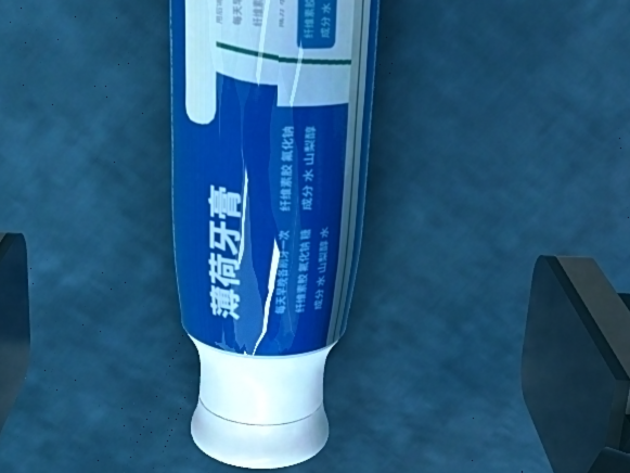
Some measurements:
**How far is the point at column 277, row 343 away from the point at column 343, row 107 in metres?**
Approx. 0.050 m.

**how far the point at column 216, row 257 from the point at column 244, row 68
Report lengths in metres.**
Approx. 0.039 m.

**How far is the point at column 205, row 436 from where the picture was taken in metres?**
Approx. 0.243 m.

**Estimate depth: the point at column 326, row 59. Report lengths in metres.**
Approx. 0.212 m.

**If you measured straight from the point at column 326, row 59 to the point at column 205, row 436 with a ruler, what would you get in metres?**
Approx. 0.089 m.

**Estimate depth: the point at column 277, row 343. Report lengths in metres.**
Approx. 0.227 m.

**Along the viewing direction, how far away is the point at column 343, row 107 in metres?**
Approx. 0.217 m.

